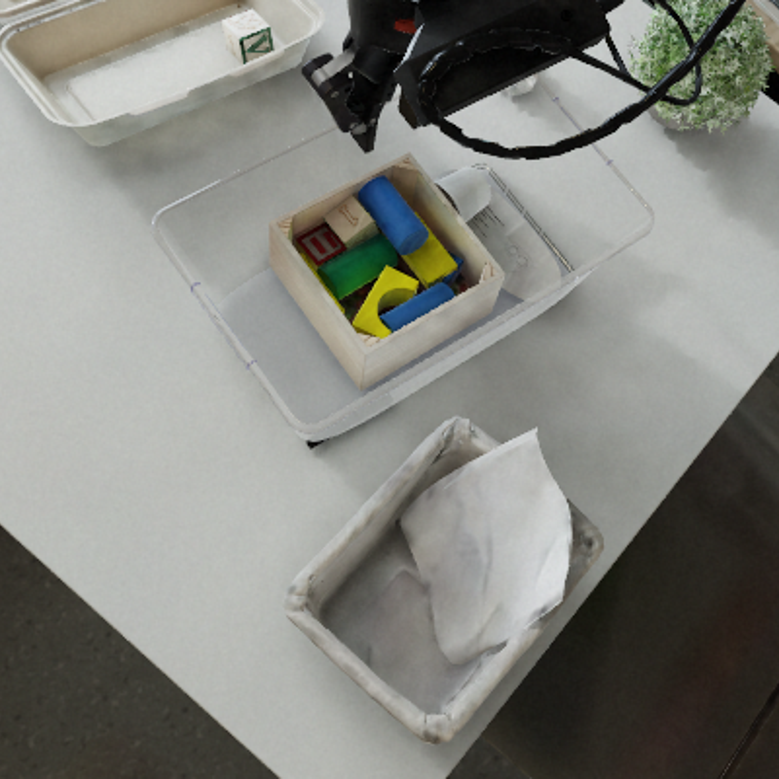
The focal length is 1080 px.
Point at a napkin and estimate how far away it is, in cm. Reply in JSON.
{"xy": [495, 519], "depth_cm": 76.5}
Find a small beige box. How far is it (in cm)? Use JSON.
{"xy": [374, 363], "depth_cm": 81.7}
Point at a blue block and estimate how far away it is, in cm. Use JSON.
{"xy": [370, 195], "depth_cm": 85.6}
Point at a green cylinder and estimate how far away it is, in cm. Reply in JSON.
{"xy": [367, 265], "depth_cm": 85.3}
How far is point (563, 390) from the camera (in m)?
0.89
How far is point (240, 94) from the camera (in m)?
0.94
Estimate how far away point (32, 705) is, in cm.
138.0
